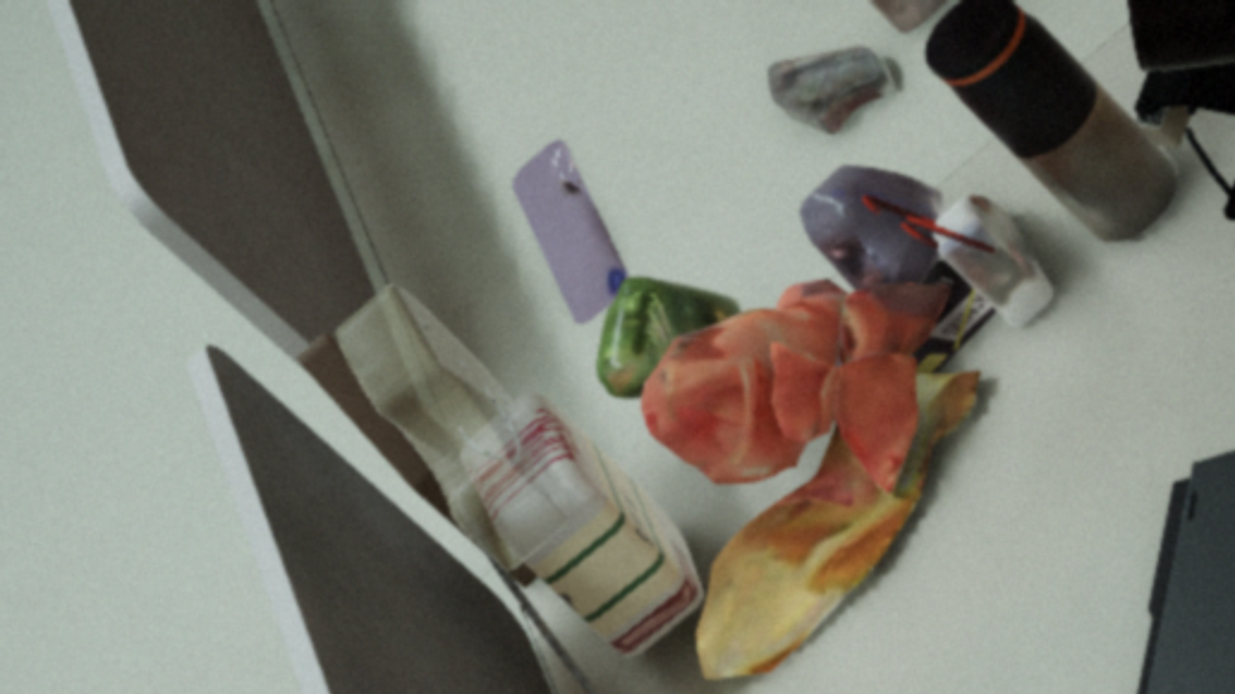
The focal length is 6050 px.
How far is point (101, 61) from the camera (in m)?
4.12
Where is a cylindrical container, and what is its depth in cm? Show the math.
Pixel: (1056, 123)
Edges: (950, 9), (1155, 221)
Size in the image = √((1155 - 950)² + (221 - 9)²) = 295 px
Physical size ≈ 18.8 cm
Depth = focal length × physical size / size in the image = 6050 × 18.8 / 295 = 385.6 cm
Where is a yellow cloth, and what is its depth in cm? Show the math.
Pixel: (814, 542)
Edges: (701, 664), (970, 371)
Size in the image = √((970 - 701)² + (664 - 371)²) = 398 px
Physical size ≈ 25.0 cm
Depth = focal length × physical size / size in the image = 6050 × 25.0 / 398 = 380.0 cm
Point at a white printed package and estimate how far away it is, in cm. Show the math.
Pixel: (549, 477)
Edges: (351, 316), (674, 626)
Size in the image = √((674 - 351)² + (626 - 316)²) = 448 px
Physical size ≈ 28.4 cm
Depth = focal length × physical size / size in the image = 6050 × 28.4 / 448 = 383.5 cm
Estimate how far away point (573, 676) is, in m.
3.91
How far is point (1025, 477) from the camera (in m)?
3.73
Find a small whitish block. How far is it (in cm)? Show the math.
Pixel: (1027, 290)
Edges: (948, 208), (1045, 306)
Size in the image = √((1045 - 948)² + (306 - 208)²) = 138 px
Physical size ≈ 8.8 cm
Depth = focal length × physical size / size in the image = 6050 × 8.8 / 138 = 385.8 cm
